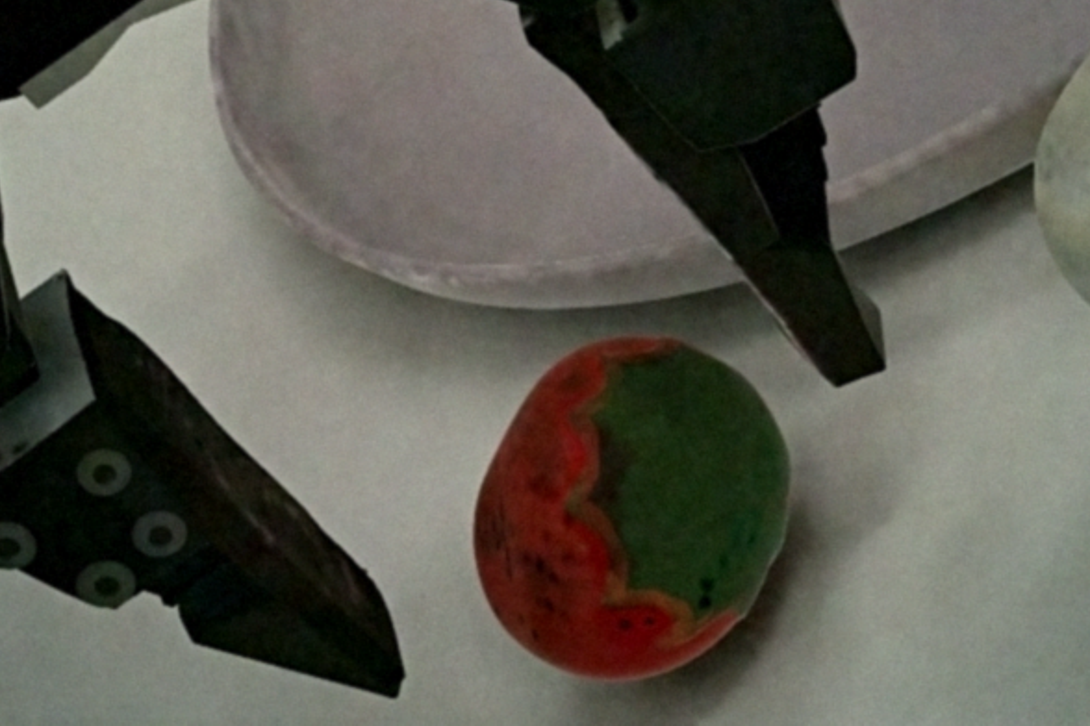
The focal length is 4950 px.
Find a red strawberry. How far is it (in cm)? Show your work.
Pixel: (629, 558)
Endpoints: (552, 665), (713, 355)
Apparent size = sqrt((713 - 552)^2 + (665 - 355)^2) = 349 px
Physical size: about 4.5 cm
Distance = focal length * physical size / apparent size = 4950 * 4.5 / 349 = 63.8 cm
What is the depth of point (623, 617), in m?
0.62
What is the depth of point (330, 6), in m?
0.81
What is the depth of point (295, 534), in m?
0.63
